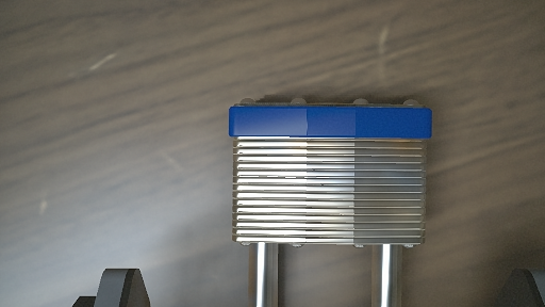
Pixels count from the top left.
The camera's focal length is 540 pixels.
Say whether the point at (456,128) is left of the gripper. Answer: no
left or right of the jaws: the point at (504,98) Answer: right
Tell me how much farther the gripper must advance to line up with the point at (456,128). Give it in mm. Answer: 49 mm
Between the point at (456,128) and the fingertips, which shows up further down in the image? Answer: the fingertips
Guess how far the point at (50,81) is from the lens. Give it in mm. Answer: 162 mm
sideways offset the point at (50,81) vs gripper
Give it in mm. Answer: left: 78 mm
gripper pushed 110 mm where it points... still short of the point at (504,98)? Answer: no
